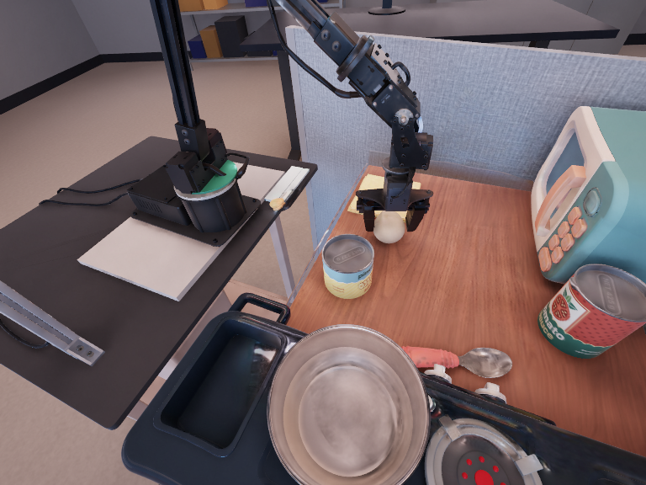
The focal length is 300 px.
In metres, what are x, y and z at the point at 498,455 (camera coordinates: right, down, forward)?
(0.137, 0.166, 0.231)

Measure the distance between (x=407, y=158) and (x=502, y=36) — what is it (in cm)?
125.4

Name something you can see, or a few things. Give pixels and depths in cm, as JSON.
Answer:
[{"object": "spoon", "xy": [502, 365], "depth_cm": 31.4}, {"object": "silver metal bowl", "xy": [325, 394], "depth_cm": 26.5}, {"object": "red tomato sauce can", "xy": [605, 331], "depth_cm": 28.1}]

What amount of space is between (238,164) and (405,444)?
570 millimetres

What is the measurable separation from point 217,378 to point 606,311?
0.381m

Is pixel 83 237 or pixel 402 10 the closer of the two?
pixel 83 237

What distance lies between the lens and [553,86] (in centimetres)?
44.7

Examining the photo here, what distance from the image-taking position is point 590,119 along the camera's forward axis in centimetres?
37.1

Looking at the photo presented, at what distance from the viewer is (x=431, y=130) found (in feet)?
1.966

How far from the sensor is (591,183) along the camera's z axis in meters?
0.323

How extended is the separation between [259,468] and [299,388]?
0.211 feet

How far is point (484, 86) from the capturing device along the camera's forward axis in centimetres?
49.9

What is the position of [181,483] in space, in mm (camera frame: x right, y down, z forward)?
(-111, 188, 232)

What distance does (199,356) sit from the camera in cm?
30.1

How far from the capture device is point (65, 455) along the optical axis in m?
0.906

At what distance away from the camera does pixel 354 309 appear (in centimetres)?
37.9

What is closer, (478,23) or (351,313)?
(351,313)

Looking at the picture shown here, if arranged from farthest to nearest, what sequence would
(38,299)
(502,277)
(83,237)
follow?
(83,237) → (38,299) → (502,277)
